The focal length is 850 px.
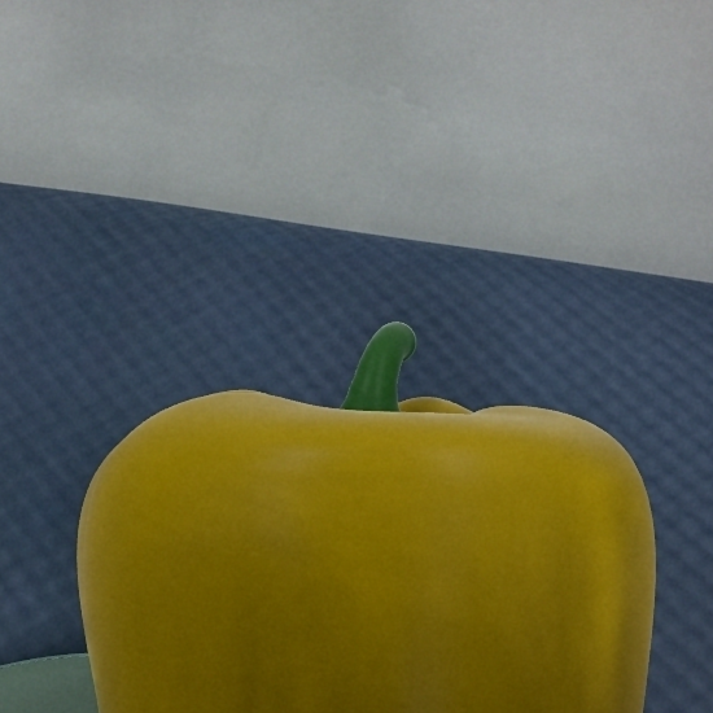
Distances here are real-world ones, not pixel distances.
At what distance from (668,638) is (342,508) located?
0.126m

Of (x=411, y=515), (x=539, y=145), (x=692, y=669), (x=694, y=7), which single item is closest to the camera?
(x=411, y=515)

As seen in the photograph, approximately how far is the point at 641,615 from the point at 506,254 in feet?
0.458

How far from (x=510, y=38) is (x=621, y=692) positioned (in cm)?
26.1

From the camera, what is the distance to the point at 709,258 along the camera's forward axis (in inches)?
10.89

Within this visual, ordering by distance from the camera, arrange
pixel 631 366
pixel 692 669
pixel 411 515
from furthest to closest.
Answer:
pixel 631 366 → pixel 692 669 → pixel 411 515

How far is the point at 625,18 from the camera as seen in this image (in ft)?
1.024

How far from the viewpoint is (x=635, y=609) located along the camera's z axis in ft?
0.340

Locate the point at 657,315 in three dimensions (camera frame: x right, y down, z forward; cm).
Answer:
(7.7, -1.0, 21.6)

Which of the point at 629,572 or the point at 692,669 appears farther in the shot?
the point at 692,669

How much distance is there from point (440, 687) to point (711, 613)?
122mm

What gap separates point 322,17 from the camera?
0.312 meters

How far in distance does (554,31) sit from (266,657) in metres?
0.277

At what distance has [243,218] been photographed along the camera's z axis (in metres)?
0.234

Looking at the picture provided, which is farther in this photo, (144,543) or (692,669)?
(692,669)

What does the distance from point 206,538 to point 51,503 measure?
114 millimetres

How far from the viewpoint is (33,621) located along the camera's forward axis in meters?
0.186

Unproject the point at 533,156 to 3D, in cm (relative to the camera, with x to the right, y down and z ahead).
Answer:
(6.1, -6.9, 29.0)

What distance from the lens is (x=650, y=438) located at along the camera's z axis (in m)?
0.202

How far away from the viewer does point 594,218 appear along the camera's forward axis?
282 millimetres

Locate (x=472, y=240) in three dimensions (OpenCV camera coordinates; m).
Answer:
(0.038, -0.038, 0.278)

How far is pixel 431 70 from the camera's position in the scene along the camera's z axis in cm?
30.3

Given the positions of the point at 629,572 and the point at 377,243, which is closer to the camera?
the point at 629,572
